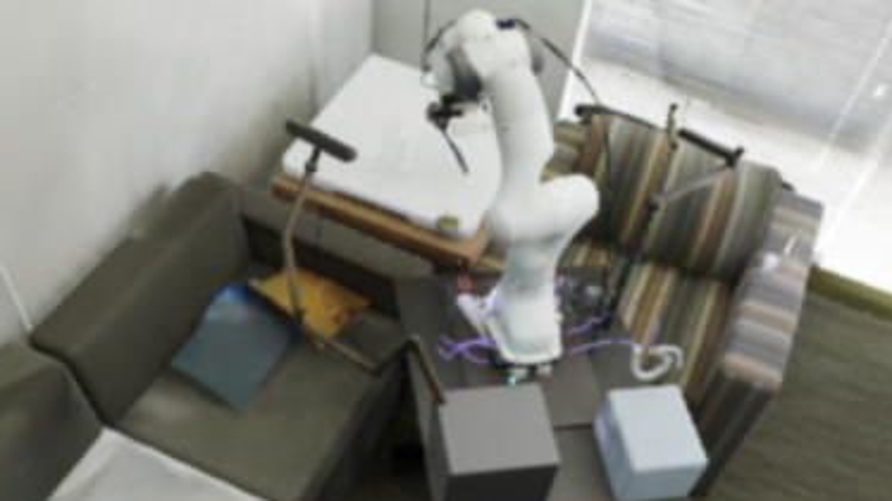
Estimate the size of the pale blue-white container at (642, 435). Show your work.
Actual span ≈ 24.0 cm
Opposite edges: (633, 389), (666, 498)
Span in pixels = √((666 − 633)² + (498 − 389)²) = 114 px
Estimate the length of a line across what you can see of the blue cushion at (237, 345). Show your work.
Actual span ≈ 23.1 cm
Opposite edges: (200, 319), (271, 370)
Span in pixels = √((271 − 200)² + (370 − 319)²) = 87 px
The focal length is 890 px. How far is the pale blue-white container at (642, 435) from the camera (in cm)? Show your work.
Depth = focal length × actual span / span in pixels = 890 × 24.0 / 114 = 187.4 cm
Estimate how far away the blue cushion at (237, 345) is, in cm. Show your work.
Depth = focal length × actual span / span in pixels = 890 × 23.1 / 87 = 236.3 cm
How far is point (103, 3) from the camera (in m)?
1.937
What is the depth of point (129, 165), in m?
2.252
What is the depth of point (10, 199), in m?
1.901
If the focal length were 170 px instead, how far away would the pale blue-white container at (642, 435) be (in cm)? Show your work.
Depth = focal length × actual span / span in pixels = 170 × 24.0 / 114 = 35.8 cm
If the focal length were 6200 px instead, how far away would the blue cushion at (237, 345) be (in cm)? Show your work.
Depth = focal length × actual span / span in pixels = 6200 × 23.1 / 87 = 1646.2 cm
